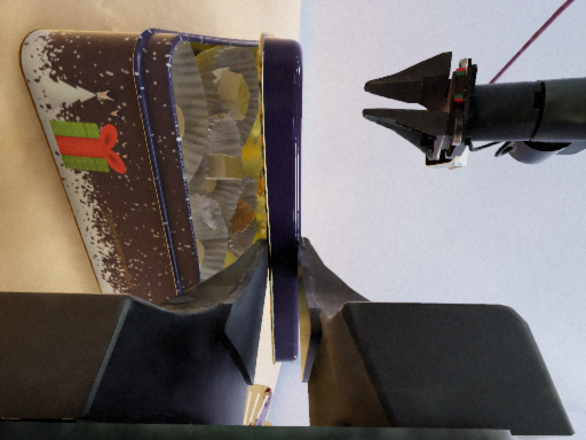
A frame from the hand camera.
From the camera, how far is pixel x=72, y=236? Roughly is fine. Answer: It's about 0.14 metres away.
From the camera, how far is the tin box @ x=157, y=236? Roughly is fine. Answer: It's about 0.13 metres away.
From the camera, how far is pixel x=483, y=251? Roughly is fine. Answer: It's about 0.74 metres away.
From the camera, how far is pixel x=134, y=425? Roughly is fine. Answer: It's about 0.03 metres away.
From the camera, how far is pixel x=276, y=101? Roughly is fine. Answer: It's about 0.11 metres away.
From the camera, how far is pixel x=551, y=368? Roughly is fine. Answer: It's about 0.81 metres away.
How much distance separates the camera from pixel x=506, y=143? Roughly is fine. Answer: Somewhere near 0.32 metres.
